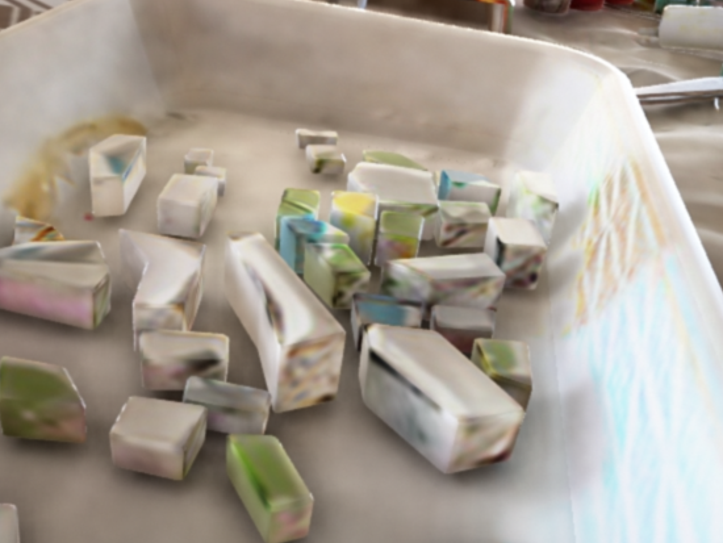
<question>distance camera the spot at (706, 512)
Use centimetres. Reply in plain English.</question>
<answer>About 9.2 cm from the camera.</answer>
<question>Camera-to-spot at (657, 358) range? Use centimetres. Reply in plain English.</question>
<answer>It's 11.9 cm away.</answer>
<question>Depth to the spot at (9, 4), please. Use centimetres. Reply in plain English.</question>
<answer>I'd say 32.2 cm.</answer>
